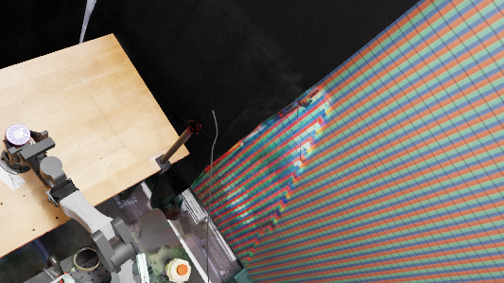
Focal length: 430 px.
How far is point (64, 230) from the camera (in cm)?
225.3
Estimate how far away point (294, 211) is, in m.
1.847
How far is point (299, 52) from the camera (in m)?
1.293
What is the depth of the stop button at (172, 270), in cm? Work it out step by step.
True span ≈ 10.6 cm
Edge pixels: (163, 268), (190, 274)
Span in the image = √((190 − 163)² + (274 − 268)²) = 28 px
Depth = focal length × true span / span in the image = 430 × 10.6 / 28 = 162.8 cm
